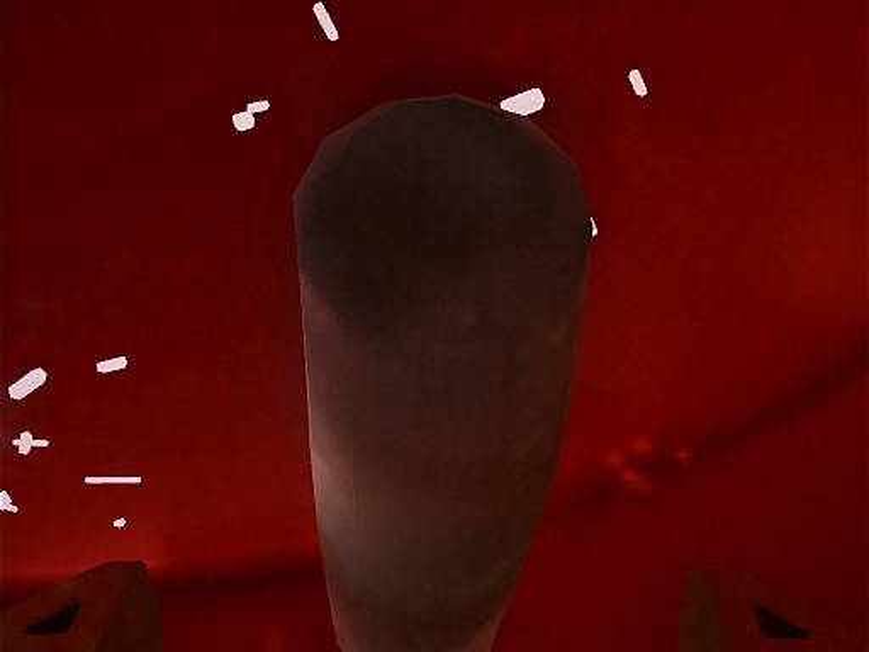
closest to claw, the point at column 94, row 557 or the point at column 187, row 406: the point at column 187, row 406
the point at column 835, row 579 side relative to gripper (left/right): right
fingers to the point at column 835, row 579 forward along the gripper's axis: 0.8 inches
